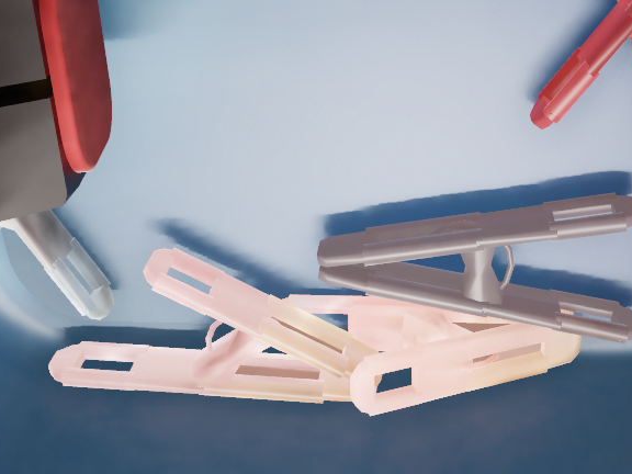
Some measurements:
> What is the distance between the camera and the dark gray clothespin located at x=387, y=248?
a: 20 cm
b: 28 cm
a
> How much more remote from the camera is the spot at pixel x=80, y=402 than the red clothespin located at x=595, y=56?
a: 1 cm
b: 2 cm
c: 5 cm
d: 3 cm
c
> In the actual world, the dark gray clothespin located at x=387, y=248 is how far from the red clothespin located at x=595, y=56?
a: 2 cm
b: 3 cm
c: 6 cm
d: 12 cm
c
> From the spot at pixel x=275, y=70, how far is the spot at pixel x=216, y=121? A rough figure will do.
2 cm
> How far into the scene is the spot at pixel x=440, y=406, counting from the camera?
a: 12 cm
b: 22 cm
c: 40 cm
b
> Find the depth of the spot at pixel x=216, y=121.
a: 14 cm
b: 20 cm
b
